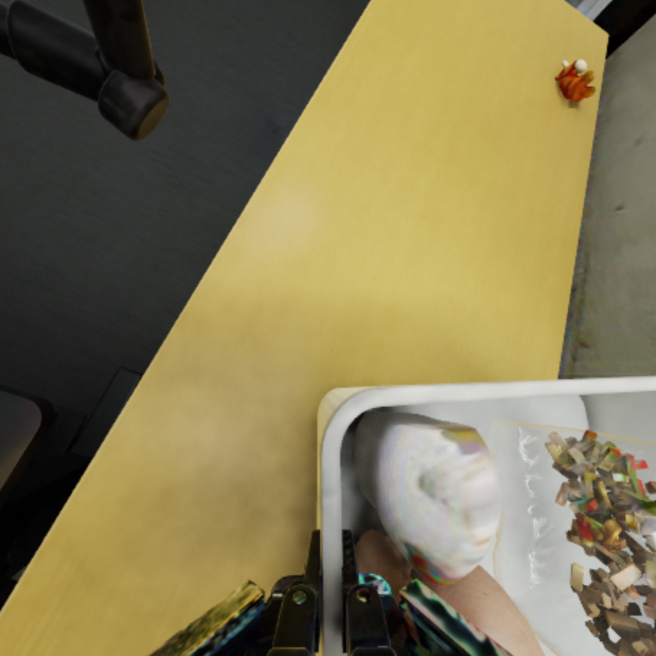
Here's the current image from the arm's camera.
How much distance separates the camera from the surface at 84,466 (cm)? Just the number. 71.8
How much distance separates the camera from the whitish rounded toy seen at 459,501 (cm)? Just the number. 11.8
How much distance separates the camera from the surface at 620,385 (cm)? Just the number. 16.7
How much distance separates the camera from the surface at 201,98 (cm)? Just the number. 110.9
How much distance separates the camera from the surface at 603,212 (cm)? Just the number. 41.2
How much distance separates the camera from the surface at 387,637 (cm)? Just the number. 8.6
